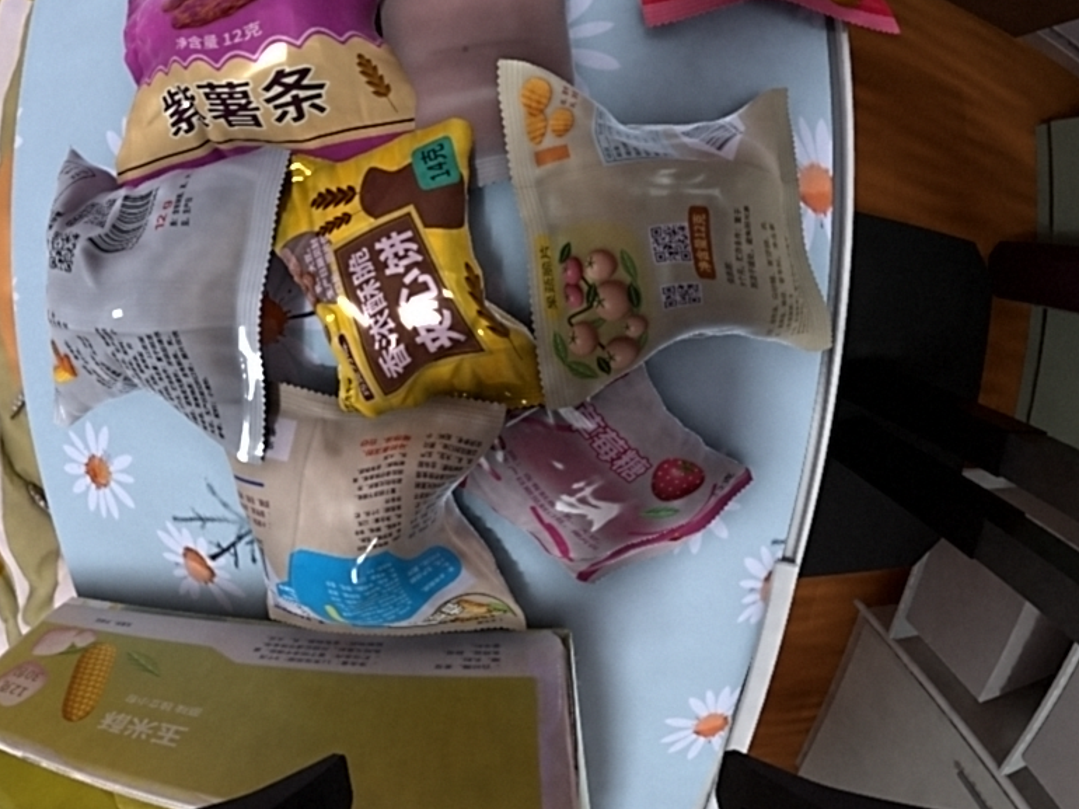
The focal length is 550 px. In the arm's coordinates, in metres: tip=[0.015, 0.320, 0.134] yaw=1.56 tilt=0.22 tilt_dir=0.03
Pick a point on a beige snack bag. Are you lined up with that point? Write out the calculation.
Beige snack bag: at (636, 213)
Spot straight below the gripper: (525, 517)
Offset right in the picture ≈ 0.029 m
Offset up in the picture ≈ 0.120 m
Picture right, in the arm's axes = (cos(yaw), sin(yaw)) = (cos(1.56), sin(1.56)) = (0.011, 1.000)
Picture up, in the arm's axes = (-sin(yaw), cos(yaw)) = (-1.000, 0.011)
Move = offset right × picture right + offset up × picture up = 0.029 × (0.011, 1.000) + 0.120 × (-1.000, 0.011) = (-0.120, 0.030) m
Goal = tip + move = (0.015, 0.320) + (-0.120, 0.030) = (-0.105, 0.350) m
Length of the move = √((-0.120)² + 0.030²) = 0.124 m
Lined up (within 0.02 m)? 0.124 ≥ 0.02, so no
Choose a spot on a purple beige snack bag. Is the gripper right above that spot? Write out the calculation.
Purple beige snack bag: at (248, 14)
Spot straight below the gripper: (525, 517)
Offset right in the picture ≈ -0.087 m
Offset up in the picture ≈ 0.192 m
Picture right, in the arm's axes = (cos(yaw), sin(yaw)) = (cos(1.56), sin(1.56)) = (0.011, 1.000)
Picture up, in the arm's axes = (-sin(yaw), cos(yaw)) = (-1.000, 0.011)
Move = offset right × picture right + offset up × picture up = -0.087 × (0.011, 1.000) + 0.192 × (-1.000, 0.011) = (-0.193, -0.085) m
Goal = tip + move = (0.015, 0.320) + (-0.193, -0.085) = (-0.178, 0.235) m
Length of the move = √((-0.193)² + (-0.085)²) = 0.211 m
Lined up (within 0.02 m)? 0.211 ≥ 0.02, so no
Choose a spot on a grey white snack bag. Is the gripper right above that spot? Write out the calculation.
Grey white snack bag: at (125, 303)
Spot straight below the gripper: (525, 517)
Offset right in the picture ≈ -0.117 m
Offset up in the picture ≈ 0.103 m
Picture right, in the arm's axes = (cos(yaw), sin(yaw)) = (cos(1.56), sin(1.56)) = (0.011, 1.000)
Picture up, in the arm's axes = (-sin(yaw), cos(yaw)) = (-1.000, 0.011)
Move = offset right × picture right + offset up × picture up = -0.117 × (0.011, 1.000) + 0.103 × (-1.000, 0.011) = (-0.104, -0.116) m
Goal = tip + move = (0.015, 0.320) + (-0.104, -0.116) = (-0.089, 0.204) m
Length of the move = √((-0.104)² + (-0.116)²) = 0.156 m
Lined up (within 0.02 m)? 0.156 ≥ 0.02, so no
